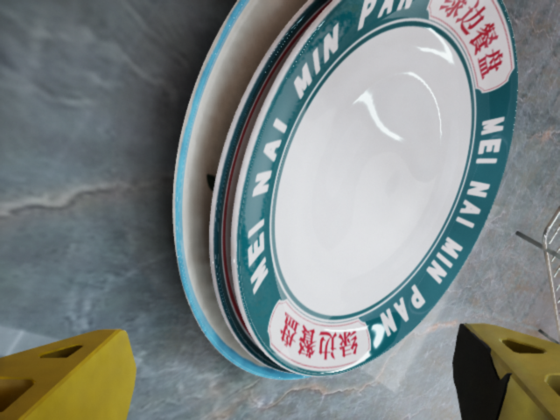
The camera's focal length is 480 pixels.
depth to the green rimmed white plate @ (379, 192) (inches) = 8.5
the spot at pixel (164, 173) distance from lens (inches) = 6.5
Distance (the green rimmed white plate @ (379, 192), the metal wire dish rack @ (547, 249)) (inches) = 9.8
